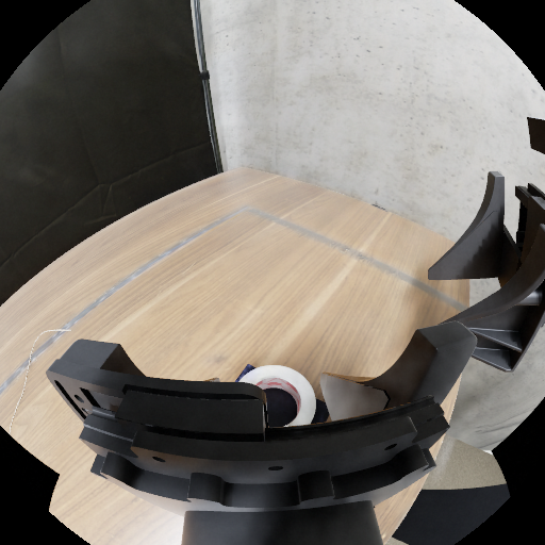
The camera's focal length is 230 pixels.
Input: Please compare pixel (434,278) and pixel (256,204) and say which is nearer to the camera.
Output: pixel (434,278)
Input: Roughly how far is pixel (377,89) from the white tape roll at (264,379) in the actual scene, in cm?
Output: 56.0
Input: camera to pixel (309,285) distance pls
Report lengths in cm.
Output: 31.0
Input: Which is closer: the white tape roll at (264,379), pixel (477,364)?
Output: white tape roll at (264,379)
Input: what is distance of pixel (364,186) to the camera
Report lengths in cm.
Output: 49.9
Input: How far is pixel (377,89) from where the picture was taken, in cm?
Output: 33.7
Input: Along the viewing direction, how far away is pixel (277,326), in cm?
Output: 26.2
